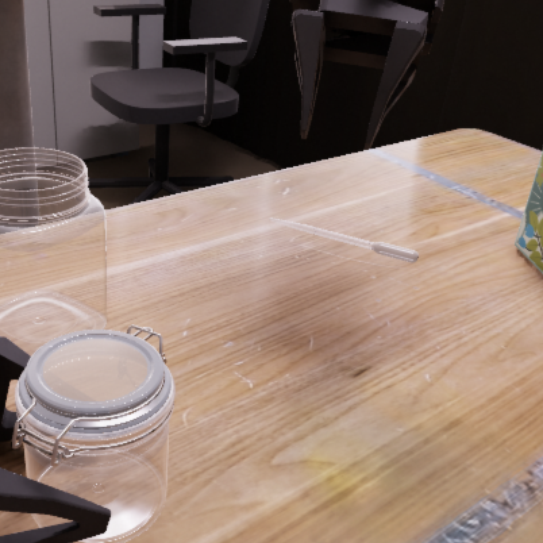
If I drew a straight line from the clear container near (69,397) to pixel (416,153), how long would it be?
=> 72.3 cm
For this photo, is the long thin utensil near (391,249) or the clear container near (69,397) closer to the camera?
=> the clear container
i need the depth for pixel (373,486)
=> 42.9 cm
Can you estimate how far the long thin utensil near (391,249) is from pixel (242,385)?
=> 24.9 cm
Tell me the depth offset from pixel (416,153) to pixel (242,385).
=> -46.2 cm
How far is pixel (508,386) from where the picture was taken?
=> 53.1 cm
